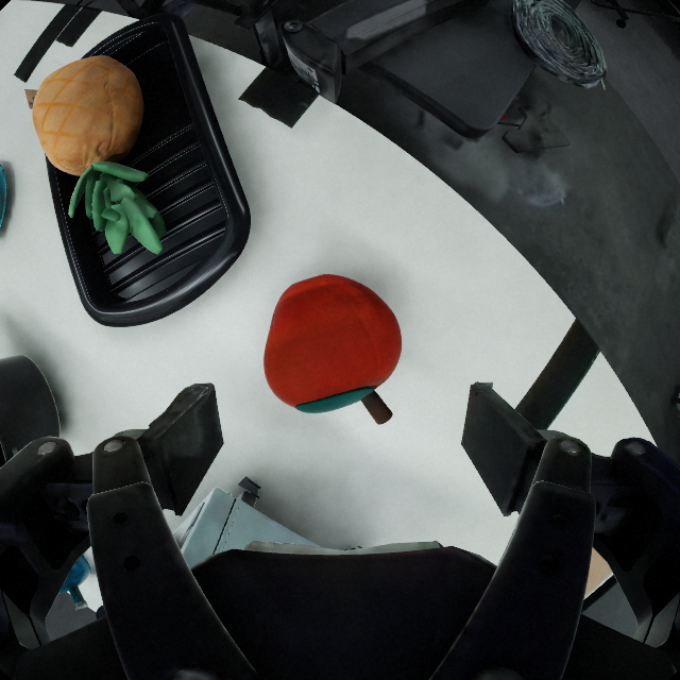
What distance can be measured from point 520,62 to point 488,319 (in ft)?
0.742

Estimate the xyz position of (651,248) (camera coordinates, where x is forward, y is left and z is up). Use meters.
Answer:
(0.936, -1.389, 0.409)

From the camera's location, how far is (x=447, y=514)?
0.908ft

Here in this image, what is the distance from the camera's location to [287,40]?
141 millimetres

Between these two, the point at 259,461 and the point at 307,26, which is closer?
the point at 307,26

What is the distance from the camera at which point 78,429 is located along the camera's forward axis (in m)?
0.252

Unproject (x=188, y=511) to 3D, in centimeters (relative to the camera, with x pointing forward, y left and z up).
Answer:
(27.4, 15.3, -17.4)

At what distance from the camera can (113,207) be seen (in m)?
0.168

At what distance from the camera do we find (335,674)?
0.021 m

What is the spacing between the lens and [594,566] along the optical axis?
1.039ft

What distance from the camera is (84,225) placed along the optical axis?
0.643 feet

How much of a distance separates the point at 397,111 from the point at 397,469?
3.358 feet

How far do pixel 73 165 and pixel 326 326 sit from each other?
20.2 centimetres

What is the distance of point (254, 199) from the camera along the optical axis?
0.678 feet

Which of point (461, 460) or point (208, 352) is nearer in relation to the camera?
point (208, 352)

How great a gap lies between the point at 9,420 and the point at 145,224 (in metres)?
0.206
